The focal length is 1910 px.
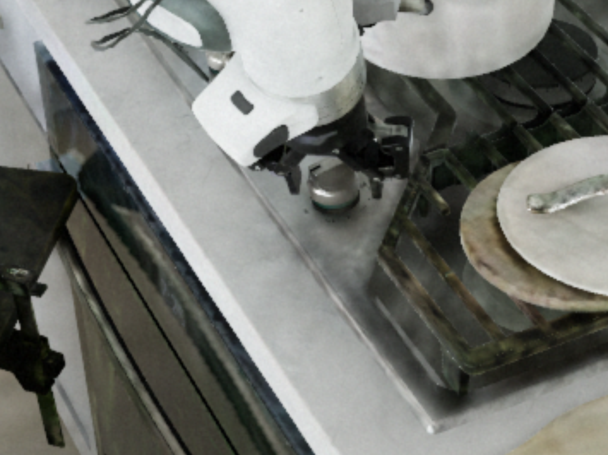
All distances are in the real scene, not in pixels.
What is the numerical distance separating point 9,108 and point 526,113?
0.771 meters

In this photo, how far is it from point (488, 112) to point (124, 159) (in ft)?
1.092

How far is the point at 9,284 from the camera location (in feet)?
5.900

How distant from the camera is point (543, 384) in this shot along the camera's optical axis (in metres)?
1.424

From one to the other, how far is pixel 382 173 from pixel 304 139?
113mm

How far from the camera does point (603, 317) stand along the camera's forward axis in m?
1.413

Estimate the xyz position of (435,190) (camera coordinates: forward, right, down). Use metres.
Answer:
(1.594, 0.110, -0.031)

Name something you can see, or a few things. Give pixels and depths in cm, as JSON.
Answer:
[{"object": "round brown disc", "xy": [490, 250], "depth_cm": 146.0}, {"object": "wooden spatula", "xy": [571, 445], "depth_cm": 137.4}]

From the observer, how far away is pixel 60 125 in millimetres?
1970

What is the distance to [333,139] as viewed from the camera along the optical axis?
4.730 ft

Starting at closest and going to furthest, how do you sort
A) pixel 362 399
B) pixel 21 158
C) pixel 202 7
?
pixel 202 7 → pixel 362 399 → pixel 21 158

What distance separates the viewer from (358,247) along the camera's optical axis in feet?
5.080

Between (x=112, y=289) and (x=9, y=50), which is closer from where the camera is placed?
(x=112, y=289)

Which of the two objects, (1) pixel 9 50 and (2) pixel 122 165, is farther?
(1) pixel 9 50

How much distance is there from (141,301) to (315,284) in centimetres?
37.3

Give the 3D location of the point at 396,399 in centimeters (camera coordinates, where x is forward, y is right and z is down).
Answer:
(142.7, 6.9, 12.8)

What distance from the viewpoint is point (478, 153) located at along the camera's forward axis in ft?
5.214

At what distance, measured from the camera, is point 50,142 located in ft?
6.729
